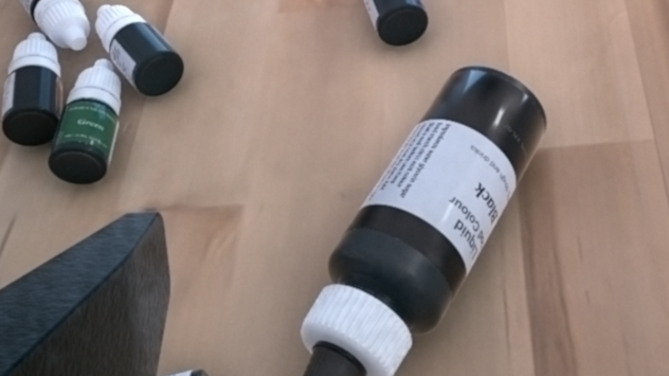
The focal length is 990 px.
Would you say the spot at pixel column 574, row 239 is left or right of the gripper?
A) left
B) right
B
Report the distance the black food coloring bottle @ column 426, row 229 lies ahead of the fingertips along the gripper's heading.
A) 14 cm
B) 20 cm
A
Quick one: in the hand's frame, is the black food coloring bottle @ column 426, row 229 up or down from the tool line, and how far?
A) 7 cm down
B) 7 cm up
A
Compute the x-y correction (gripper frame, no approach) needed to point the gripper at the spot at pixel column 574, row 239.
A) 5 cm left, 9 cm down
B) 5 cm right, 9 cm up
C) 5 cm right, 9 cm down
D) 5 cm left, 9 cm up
C
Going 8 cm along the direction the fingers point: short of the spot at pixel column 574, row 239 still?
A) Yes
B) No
A
